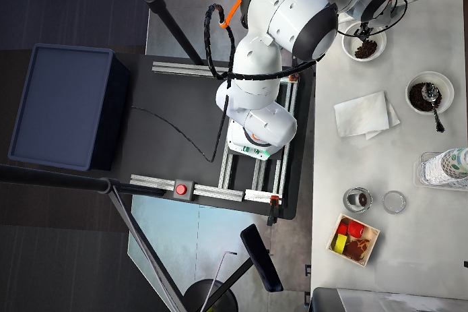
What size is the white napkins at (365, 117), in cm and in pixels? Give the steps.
True size ≈ 20.4 cm
Edge pixels: (337, 126), (393, 109)
Apparent size = √((393 − 337)² + (126 − 109)²) = 59 px
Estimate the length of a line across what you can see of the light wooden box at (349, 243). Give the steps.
True size ≈ 13.3 cm
Edge pixels: (344, 257), (360, 221)
Apparent size = √((360 − 344)² + (257 − 221)²) = 39 px
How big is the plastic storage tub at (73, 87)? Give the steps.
True size ≈ 47.9 cm
Edge pixels: (58, 167), (82, 46)
Apparent size = √((82 − 58)² + (167 − 46)²) = 123 px
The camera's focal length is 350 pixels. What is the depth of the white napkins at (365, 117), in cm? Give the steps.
Distance = focal length × true size / apparent size = 350 × 20.4 / 59 = 121.0 cm
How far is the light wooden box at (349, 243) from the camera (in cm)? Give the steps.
Distance = focal length × true size / apparent size = 350 × 13.3 / 39 = 119.4 cm
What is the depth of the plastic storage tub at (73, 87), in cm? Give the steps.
Distance = focal length × true size / apparent size = 350 × 47.9 / 123 = 136.3 cm
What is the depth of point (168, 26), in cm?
111.3
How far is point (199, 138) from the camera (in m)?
1.40
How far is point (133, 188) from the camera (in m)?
1.13
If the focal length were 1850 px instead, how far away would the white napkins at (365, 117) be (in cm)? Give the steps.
Distance = focal length × true size / apparent size = 1850 × 20.4 / 59 = 639.7 cm
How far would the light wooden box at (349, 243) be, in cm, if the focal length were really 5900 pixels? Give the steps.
Distance = focal length × true size / apparent size = 5900 × 13.3 / 39 = 2012.1 cm
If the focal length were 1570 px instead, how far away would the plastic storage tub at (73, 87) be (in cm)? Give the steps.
Distance = focal length × true size / apparent size = 1570 × 47.9 / 123 = 611.4 cm
